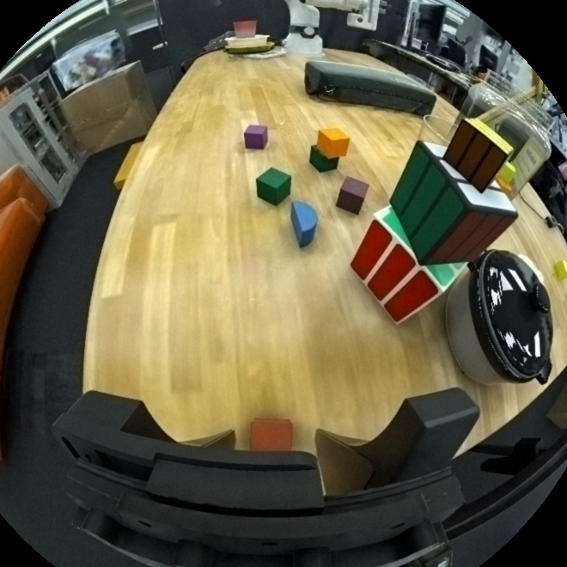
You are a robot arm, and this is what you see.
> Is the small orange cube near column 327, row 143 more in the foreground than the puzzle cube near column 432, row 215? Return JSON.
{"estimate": false}
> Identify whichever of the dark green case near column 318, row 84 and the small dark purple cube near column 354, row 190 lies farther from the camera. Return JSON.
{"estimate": "dark green case"}
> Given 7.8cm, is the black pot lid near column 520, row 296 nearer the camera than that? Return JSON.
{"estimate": false}
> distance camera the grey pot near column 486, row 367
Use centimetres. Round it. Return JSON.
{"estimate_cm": 14}
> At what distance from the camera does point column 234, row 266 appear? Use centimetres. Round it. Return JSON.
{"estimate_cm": 21}
